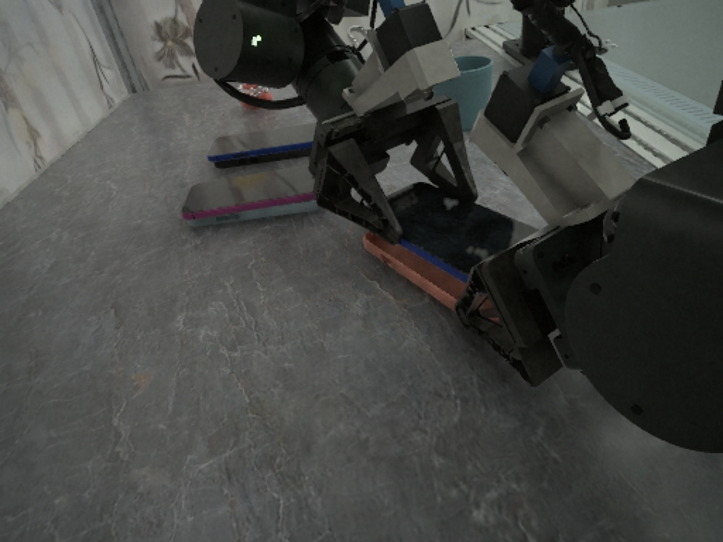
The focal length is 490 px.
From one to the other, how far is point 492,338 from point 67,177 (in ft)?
2.019

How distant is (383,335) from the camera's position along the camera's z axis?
1.056 feet

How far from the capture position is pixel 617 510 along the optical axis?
21.3 centimetres

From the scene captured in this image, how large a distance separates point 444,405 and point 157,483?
0.157m

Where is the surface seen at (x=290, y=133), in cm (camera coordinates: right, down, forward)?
(-9.0, -17.4, 61.4)

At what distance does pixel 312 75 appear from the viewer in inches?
15.09

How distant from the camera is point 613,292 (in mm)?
133

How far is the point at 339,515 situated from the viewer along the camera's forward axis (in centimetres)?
22.7

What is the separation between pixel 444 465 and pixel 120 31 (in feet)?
3.658

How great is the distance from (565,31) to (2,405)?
38.8 cm

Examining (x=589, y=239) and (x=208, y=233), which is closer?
(x=589, y=239)

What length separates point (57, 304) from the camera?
0.403m

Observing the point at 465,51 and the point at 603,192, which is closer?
the point at 603,192

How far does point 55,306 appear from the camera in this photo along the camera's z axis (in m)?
0.400

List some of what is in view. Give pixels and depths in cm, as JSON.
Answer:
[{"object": "light blue phone case", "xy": [300, 208], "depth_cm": 47.1}, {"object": "black phone case", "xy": [219, 165], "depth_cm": 59.1}]

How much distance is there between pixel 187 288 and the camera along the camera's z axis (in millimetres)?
397

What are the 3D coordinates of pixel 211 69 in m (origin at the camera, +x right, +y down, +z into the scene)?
(-0.108, -0.145, 0.350)

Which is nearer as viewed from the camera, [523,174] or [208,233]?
[523,174]
